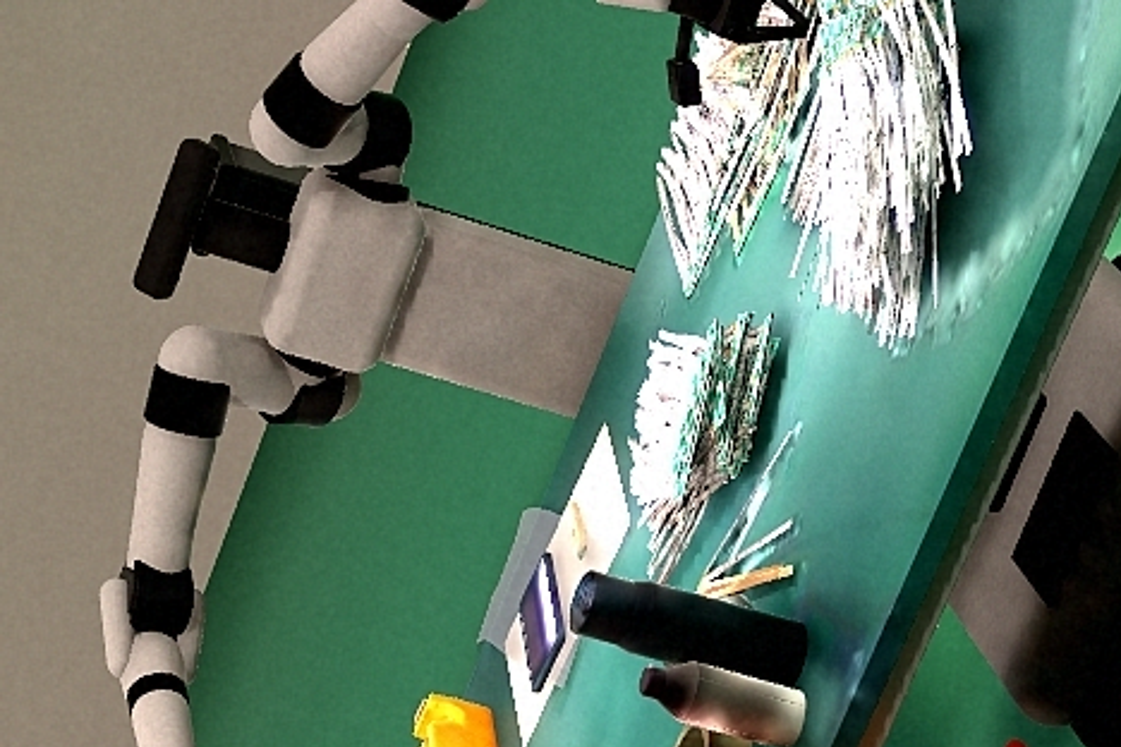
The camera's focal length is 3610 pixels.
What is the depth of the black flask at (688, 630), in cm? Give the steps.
Actual span ≈ 21.4 cm
Edge pixels: (572, 599), (804, 661)
Apparent span = √((804 − 572)² + (661 − 599)²) = 240 px
Distance = focal length × actual span ÷ apparent span = 3610 × 21.4 ÷ 240 = 321.9 cm
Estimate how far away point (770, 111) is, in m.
3.656
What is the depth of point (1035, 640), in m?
4.199
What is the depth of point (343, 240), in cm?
389.0
